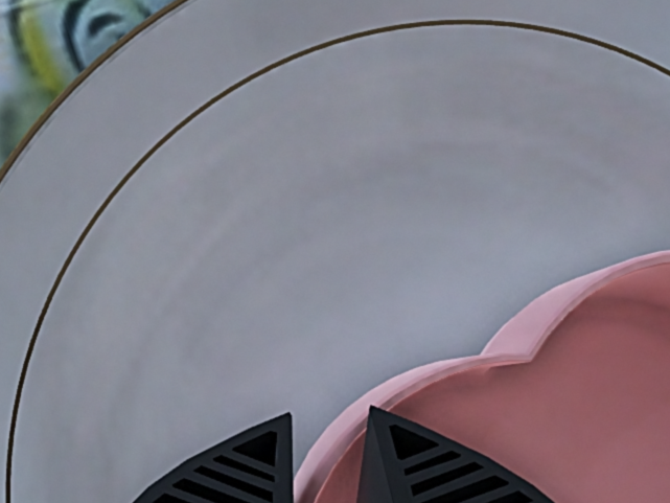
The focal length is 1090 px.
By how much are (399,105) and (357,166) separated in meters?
0.01

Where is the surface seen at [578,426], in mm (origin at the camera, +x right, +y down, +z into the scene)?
(31, 22, 141)

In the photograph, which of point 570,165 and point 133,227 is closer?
point 133,227

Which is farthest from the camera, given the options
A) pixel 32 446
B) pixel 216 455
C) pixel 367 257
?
pixel 367 257

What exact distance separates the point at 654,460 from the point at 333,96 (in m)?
0.06

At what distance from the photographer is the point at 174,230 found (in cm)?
14.9

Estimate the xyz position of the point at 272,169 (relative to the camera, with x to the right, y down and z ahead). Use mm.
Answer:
(-9, -11, 154)

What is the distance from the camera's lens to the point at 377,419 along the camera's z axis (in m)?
0.11

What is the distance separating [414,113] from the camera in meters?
0.16

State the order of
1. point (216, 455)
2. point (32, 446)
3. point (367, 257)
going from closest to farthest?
point (216, 455) < point (32, 446) < point (367, 257)

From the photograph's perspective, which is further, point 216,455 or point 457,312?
point 457,312

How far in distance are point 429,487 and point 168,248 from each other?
6.0cm

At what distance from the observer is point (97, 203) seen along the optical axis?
5.57 inches

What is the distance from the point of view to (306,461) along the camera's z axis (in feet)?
0.41

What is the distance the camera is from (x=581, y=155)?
0.17m

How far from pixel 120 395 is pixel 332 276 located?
0.115 feet

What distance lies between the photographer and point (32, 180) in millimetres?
137

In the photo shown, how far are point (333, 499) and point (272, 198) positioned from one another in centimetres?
4.5

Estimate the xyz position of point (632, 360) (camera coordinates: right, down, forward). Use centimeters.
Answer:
(3.8, 1.4, 14.3)

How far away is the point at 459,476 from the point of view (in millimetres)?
105

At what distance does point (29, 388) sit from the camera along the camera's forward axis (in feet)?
0.46

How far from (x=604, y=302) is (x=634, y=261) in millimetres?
20

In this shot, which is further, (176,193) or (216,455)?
(176,193)
